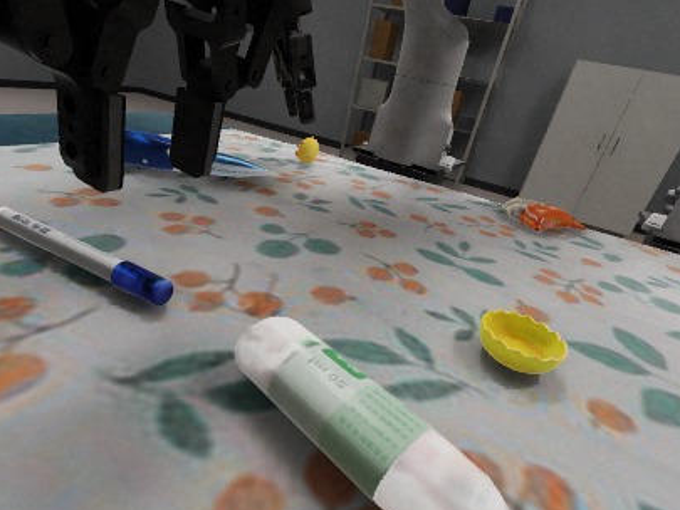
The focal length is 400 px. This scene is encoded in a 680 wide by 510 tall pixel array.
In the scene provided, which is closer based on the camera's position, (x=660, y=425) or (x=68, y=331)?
(x=68, y=331)

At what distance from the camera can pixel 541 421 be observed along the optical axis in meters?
0.200

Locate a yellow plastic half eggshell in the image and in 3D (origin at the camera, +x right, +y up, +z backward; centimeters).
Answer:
[546, 349], at (12.2, -5.9, -24.5)

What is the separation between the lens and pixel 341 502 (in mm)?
137

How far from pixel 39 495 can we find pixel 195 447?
49mm

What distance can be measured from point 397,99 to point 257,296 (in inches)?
23.47

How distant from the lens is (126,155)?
1.342 ft

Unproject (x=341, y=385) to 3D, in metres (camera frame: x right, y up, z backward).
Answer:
(0.000, -0.051, -0.151)

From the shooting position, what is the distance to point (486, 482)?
12.8 centimetres

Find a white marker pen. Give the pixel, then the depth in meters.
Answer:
(52, 240), 0.230 meters

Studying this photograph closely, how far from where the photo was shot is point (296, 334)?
0.173 m

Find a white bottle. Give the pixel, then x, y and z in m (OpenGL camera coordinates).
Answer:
(294, 356), at (-0.020, -0.043, -0.161)

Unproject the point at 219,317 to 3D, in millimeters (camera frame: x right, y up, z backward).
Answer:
(-69, -37, -220)

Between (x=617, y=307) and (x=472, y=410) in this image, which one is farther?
(x=617, y=307)

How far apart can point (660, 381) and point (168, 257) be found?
327 millimetres

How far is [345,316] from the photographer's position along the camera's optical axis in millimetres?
249

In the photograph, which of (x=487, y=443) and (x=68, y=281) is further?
(x=68, y=281)

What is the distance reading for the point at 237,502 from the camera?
129mm

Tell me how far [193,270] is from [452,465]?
0.643ft

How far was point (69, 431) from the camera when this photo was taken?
138mm
